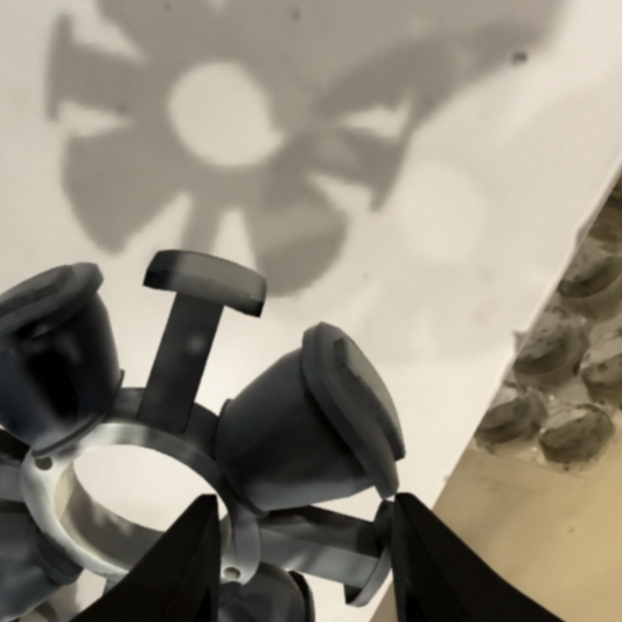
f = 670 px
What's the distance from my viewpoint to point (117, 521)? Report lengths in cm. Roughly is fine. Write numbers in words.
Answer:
Thirteen centimetres.
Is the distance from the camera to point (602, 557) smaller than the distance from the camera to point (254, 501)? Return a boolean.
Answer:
False
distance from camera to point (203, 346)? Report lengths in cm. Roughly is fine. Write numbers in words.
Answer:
Ten centimetres.
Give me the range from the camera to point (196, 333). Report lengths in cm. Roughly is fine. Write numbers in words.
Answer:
Ten centimetres.
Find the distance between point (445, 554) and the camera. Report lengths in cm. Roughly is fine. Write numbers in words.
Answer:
Nine centimetres.
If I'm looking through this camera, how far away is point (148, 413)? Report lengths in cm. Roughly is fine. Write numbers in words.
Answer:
Eleven centimetres.
